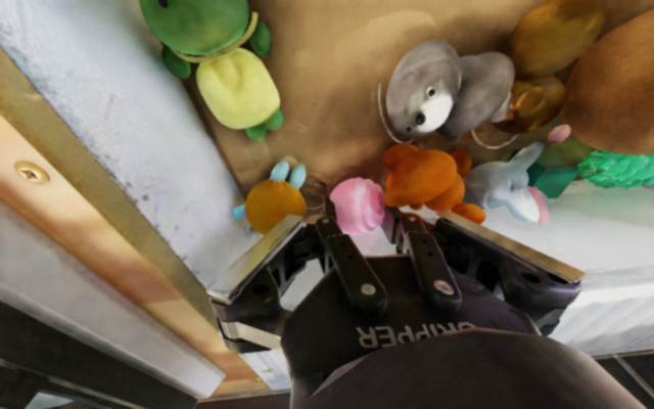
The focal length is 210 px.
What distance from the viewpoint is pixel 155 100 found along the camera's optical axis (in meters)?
0.097

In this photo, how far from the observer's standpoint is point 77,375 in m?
0.082

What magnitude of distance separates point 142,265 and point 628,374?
1.117 feet

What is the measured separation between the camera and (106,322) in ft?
0.287

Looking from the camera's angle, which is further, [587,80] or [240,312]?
[587,80]

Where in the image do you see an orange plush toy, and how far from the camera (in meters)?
(430, 171), 0.125 meters

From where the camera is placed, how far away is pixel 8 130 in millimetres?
52

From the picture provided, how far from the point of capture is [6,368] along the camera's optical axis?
0.071 metres

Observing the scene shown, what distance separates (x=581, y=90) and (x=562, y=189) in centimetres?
7.7

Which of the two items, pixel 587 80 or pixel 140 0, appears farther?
pixel 587 80

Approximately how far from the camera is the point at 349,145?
0.154m

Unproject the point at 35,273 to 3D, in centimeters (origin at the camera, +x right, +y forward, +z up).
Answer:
(-9.3, 6.8, -2.2)

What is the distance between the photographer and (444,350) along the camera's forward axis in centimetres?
3.7

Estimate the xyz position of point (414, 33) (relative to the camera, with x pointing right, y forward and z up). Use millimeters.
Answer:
(47, 115, 92)

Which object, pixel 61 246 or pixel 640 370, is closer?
pixel 61 246

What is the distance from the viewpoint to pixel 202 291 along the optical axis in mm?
112

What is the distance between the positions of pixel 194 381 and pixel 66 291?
98mm

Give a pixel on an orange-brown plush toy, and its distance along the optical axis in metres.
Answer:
(281, 198), 0.141 metres

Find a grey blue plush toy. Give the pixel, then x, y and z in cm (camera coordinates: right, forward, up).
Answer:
(503,186), at (12.5, 15.2, 1.3)

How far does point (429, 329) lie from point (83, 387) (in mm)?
133
